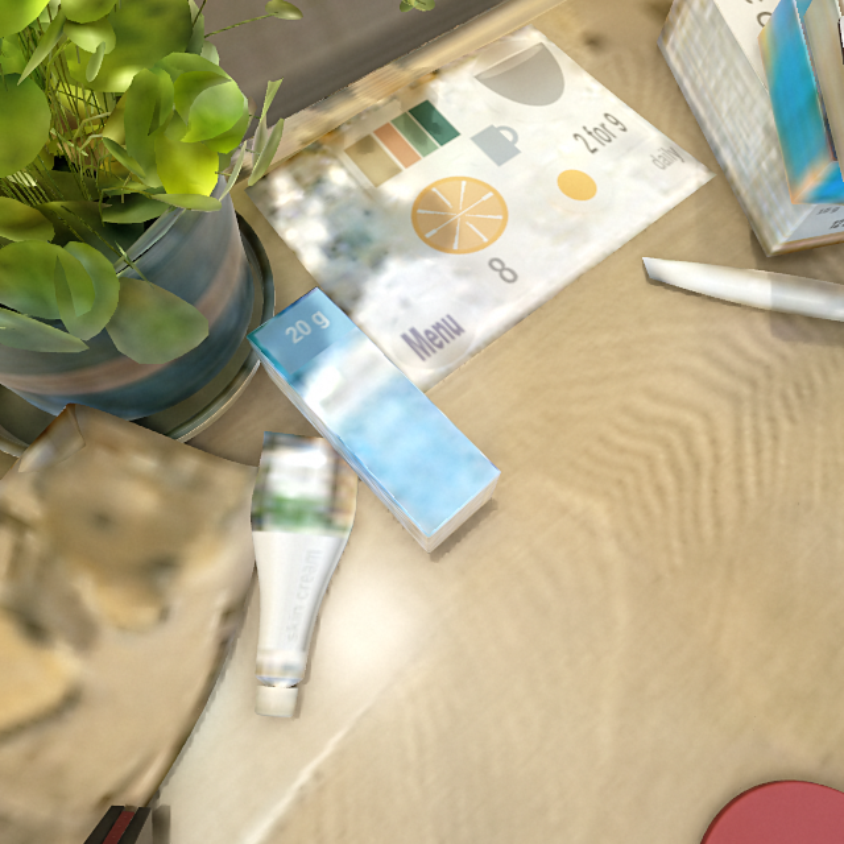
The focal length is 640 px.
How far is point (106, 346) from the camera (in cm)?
22.7
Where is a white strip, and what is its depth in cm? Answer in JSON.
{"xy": [719, 278], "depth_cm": 32.2}
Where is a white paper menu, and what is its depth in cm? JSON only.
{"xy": [430, 259], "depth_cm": 32.8}
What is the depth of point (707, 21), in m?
0.343
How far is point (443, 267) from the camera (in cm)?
32.6
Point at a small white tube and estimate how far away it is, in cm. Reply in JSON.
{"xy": [317, 492], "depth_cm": 27.6}
